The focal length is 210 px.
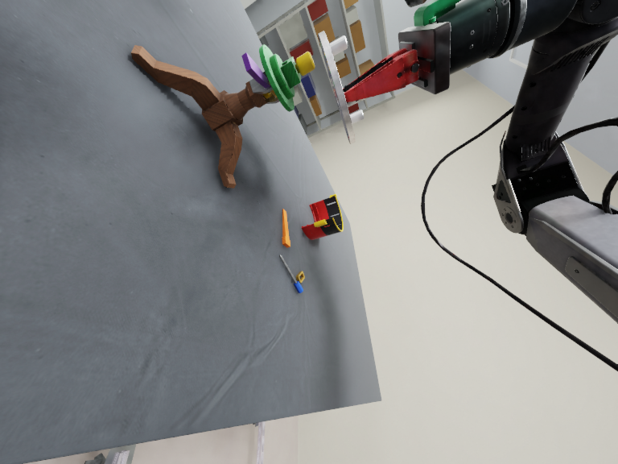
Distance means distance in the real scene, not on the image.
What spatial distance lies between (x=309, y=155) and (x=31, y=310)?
0.81 meters

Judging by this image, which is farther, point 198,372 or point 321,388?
point 321,388

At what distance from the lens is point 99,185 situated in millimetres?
161

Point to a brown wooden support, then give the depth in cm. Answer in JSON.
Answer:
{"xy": [226, 170], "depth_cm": 28.5}

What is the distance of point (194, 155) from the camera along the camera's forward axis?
261mm

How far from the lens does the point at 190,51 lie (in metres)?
0.31

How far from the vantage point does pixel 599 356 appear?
0.23m

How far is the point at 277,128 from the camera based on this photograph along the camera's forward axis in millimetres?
570

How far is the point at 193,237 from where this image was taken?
0.23 m

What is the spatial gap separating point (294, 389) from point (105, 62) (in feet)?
1.44

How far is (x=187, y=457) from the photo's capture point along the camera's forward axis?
0.98 metres

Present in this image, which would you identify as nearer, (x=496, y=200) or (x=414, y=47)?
(x=414, y=47)

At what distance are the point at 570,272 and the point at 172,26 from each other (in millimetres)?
637

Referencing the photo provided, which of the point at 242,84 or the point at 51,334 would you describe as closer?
the point at 51,334

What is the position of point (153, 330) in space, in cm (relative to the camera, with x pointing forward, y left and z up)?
(16.7, 12.3, -7.8)

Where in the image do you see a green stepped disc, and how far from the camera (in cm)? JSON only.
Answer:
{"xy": [272, 64], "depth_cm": 23.1}

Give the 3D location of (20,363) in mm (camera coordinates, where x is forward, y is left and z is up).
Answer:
(108, 148, -67)

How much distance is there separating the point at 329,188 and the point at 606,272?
866 millimetres

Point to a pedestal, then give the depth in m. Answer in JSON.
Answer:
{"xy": [212, 107], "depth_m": 0.263}

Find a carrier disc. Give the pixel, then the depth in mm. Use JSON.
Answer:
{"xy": [342, 44], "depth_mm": 276}

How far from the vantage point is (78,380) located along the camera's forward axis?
4.89 inches
